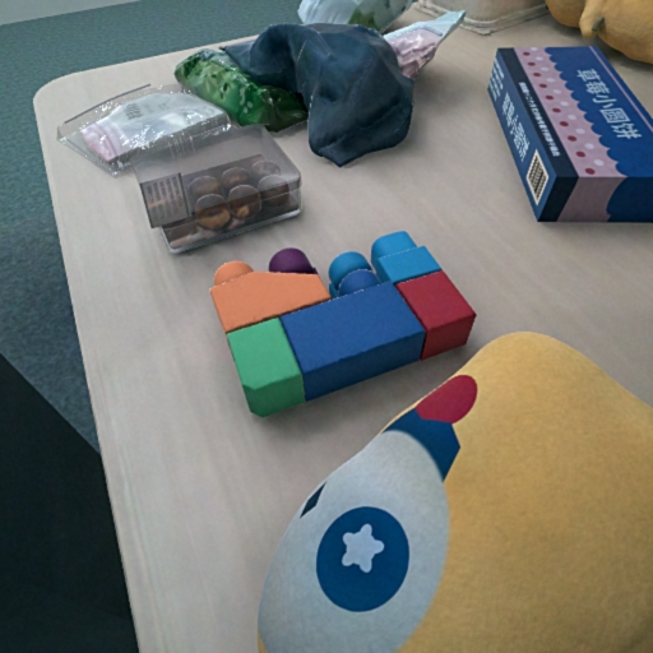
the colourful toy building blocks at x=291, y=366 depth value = 240 millimetres
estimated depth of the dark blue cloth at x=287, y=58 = 419 millimetres
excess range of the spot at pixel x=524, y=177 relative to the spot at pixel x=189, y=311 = 73 millimetres
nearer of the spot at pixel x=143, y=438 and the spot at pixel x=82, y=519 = The spot at pixel x=143, y=438
